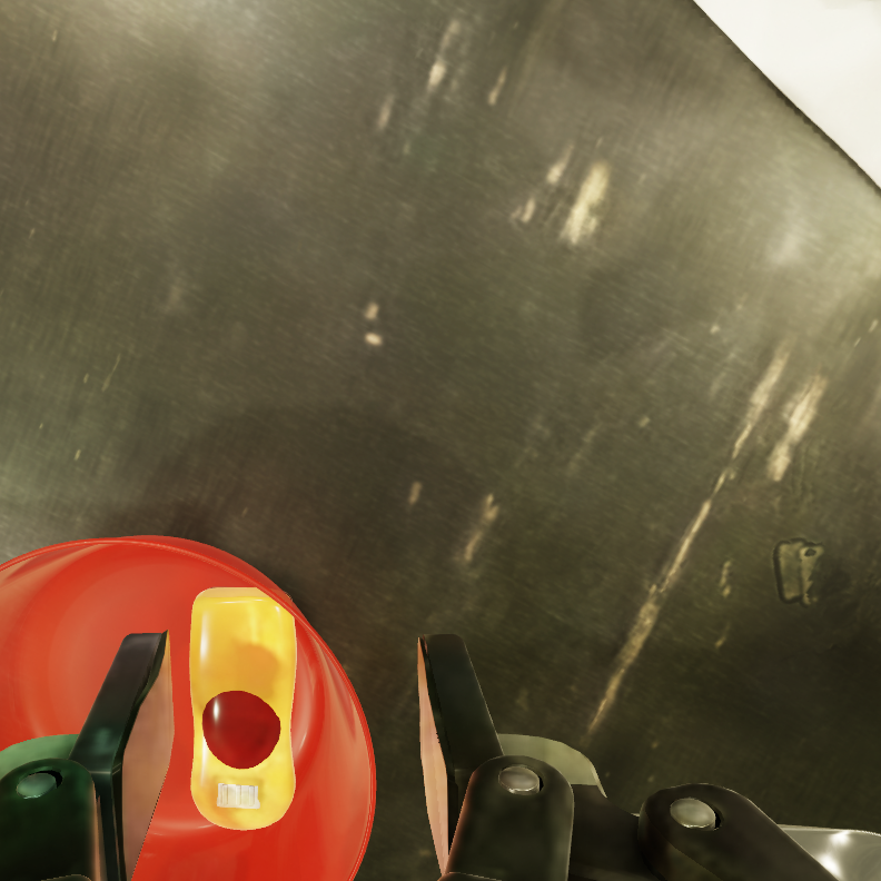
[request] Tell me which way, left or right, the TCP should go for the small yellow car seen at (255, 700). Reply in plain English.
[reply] Relative to my fingers, the small yellow car seen at (255, 700) is on my left.
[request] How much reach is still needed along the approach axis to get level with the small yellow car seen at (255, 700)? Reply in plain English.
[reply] Measured along the approach axis, the fingertips are short of the small yellow car seen at (255, 700) by 0.088 m.
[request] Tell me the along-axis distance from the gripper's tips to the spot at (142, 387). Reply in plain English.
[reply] Along the gripper's pointing direction, the spot at (142, 387) lies ahead of the fingertips by 0.113 m.
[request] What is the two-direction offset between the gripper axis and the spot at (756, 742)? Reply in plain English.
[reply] The in-plane displacement from the gripper axis to the spot at (756, 742) amounts to 0.126 m right and 0.074 m down.
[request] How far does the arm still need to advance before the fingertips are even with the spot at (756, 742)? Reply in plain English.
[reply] The gripper's remaining advance to be level with the spot at (756, 742) is 0.096 m.
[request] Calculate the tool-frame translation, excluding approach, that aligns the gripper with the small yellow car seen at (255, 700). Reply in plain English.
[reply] In the gripper's frame, pointing the fingers straight at the small yellow car seen at (255, 700) calls for a shift of 0.016 m left and 0.056 m down.
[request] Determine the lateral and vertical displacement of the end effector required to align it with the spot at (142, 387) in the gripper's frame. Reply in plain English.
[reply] The in-plane displacement between the gripper axis and the spot at (142, 387) amounts to 0.047 m left and 0.026 m up.
